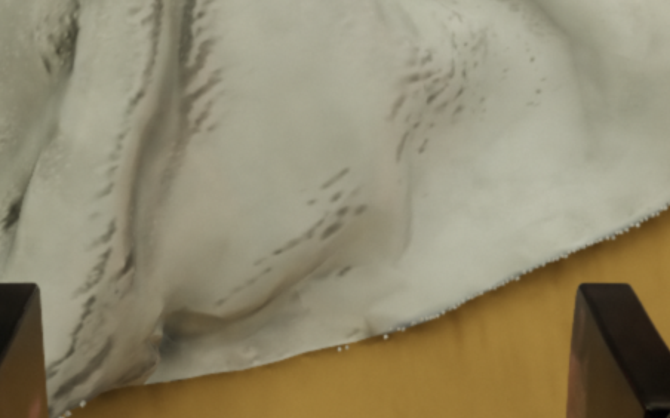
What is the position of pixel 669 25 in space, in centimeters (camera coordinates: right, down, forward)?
(7.8, -4.3, 32.4)

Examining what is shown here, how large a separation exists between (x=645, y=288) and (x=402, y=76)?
9.3cm

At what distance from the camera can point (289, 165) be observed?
312mm

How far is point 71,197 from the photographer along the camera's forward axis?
26.9cm

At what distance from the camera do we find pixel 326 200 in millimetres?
320

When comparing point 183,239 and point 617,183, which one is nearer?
point 183,239

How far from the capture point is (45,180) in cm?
27.1

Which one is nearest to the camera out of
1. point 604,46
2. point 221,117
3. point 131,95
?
point 131,95

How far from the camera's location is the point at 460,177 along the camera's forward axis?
34.5 centimetres

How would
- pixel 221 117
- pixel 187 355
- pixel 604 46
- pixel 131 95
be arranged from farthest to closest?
pixel 187 355 → pixel 604 46 → pixel 221 117 → pixel 131 95

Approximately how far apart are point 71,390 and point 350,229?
78 millimetres

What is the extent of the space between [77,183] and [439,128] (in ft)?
0.33

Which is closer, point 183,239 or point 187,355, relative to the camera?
point 183,239

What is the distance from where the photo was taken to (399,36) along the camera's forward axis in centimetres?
31.2

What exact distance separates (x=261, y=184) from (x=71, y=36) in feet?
0.20

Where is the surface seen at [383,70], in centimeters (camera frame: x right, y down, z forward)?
(1.1, -3.1, 31.1)

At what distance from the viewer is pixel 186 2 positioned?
284mm

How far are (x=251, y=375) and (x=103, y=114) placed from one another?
0.380 feet

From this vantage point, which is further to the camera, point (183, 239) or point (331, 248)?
point (331, 248)

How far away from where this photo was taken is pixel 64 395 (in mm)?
296

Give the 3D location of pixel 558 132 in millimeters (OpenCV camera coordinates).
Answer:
(56, -19, 345)

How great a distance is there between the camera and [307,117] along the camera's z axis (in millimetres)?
308

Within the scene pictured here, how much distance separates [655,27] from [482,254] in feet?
0.23
